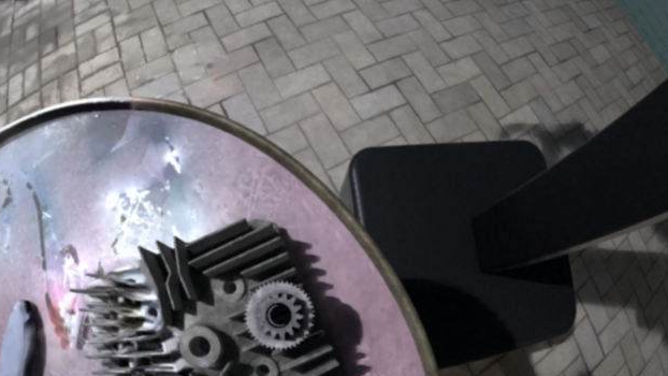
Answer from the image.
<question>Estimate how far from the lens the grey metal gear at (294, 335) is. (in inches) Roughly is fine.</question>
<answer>8 in</answer>
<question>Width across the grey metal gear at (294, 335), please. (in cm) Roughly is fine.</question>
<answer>4 cm</answer>
